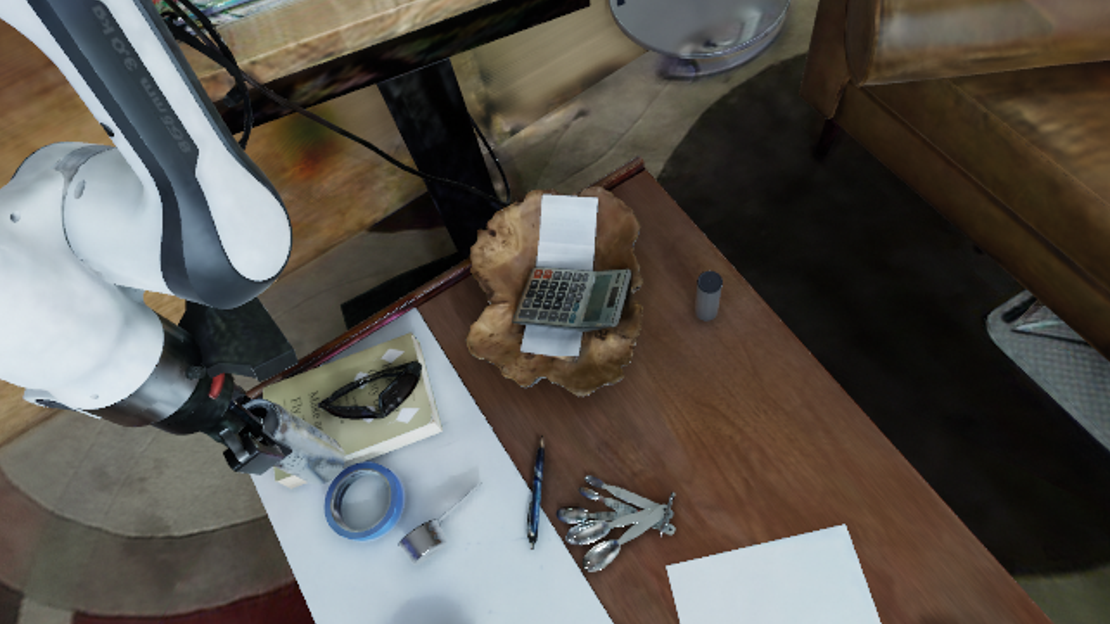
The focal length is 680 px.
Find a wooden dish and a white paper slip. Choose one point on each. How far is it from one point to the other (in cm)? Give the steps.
Wooden dish: pixel (510, 251), depth ≈ 94.3 cm
White paper slip: pixel (574, 225), depth ≈ 95.5 cm
Offset in the image plane ≈ 9.7 cm
Depth offset = 95.5 - 94.3 = 1.2 cm
Distance = sqrt(offset in the image plane^2 + depth offset^2) = sqrt(9.7^2 + 1.2^2) = 9.8 cm
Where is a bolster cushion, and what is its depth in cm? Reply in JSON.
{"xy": [956, 7], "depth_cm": 89.6}
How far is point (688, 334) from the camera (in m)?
0.905
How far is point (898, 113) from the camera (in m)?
1.166
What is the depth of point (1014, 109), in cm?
100.6
